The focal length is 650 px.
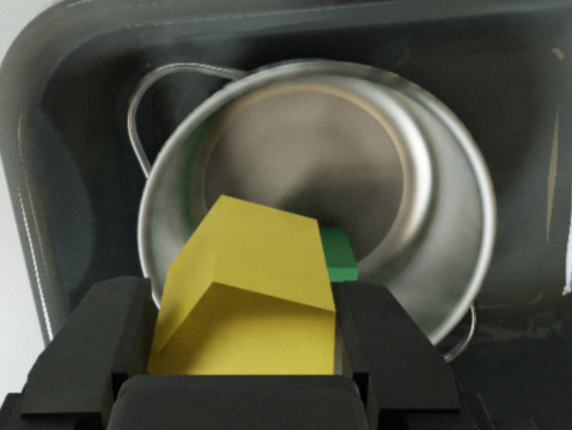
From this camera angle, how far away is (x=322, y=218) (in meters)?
0.276

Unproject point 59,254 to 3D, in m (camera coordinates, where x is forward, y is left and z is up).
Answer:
(0.211, 0.075, -0.013)

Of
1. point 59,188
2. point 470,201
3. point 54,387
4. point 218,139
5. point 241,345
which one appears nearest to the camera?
point 54,387

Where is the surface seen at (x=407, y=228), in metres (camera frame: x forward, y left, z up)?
(0.279, -0.051, -0.005)

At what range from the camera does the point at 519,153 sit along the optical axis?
27.2 centimetres

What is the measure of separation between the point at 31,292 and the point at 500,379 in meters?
0.191

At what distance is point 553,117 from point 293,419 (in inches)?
9.13

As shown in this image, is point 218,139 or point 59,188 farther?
point 218,139

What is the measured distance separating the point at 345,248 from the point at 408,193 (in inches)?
1.56

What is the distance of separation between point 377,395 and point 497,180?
0.190 meters

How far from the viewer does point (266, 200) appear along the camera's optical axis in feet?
0.889

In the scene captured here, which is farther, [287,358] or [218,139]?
[218,139]

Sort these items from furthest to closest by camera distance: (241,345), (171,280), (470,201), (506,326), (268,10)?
1. (506,326)
2. (470,201)
3. (268,10)
4. (171,280)
5. (241,345)

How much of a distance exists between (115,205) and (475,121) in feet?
0.483

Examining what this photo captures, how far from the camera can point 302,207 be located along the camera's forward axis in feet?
0.897

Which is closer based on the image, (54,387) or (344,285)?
(54,387)

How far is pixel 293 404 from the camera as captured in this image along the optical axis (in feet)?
0.235

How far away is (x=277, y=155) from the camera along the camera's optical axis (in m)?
0.264

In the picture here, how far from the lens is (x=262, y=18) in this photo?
0.195m

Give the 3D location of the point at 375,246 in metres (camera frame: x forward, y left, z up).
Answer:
(0.282, -0.038, -0.013)

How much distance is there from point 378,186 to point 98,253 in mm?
116

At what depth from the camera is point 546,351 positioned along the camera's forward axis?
29.2cm

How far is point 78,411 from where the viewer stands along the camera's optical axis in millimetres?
98
